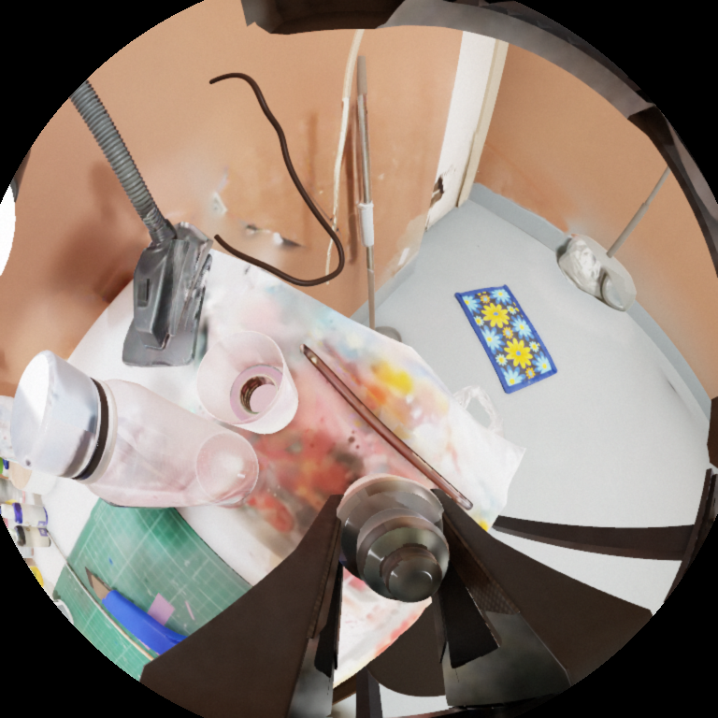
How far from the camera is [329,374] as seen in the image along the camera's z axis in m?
0.187

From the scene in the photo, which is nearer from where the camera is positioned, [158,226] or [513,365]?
[158,226]

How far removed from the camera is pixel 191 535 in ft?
0.454

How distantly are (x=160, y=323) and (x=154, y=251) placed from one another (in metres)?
0.065

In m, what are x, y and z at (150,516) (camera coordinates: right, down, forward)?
(-0.162, 0.123, 0.140)

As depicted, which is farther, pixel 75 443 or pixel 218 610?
pixel 218 610

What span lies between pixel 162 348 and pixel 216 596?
210mm

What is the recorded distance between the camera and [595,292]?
102.9cm

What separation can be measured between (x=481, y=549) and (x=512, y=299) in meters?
1.333

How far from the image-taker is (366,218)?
1.675ft

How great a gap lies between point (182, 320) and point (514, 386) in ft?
3.535

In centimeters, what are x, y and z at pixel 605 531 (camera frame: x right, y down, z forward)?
(46.7, 32.7, 27.8)

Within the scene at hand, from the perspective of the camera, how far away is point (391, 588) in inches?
1.29

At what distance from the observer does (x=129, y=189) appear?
0.394 feet

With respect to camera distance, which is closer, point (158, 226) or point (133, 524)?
point (133, 524)

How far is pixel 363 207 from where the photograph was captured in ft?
1.619

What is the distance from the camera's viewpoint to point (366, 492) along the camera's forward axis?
68 mm
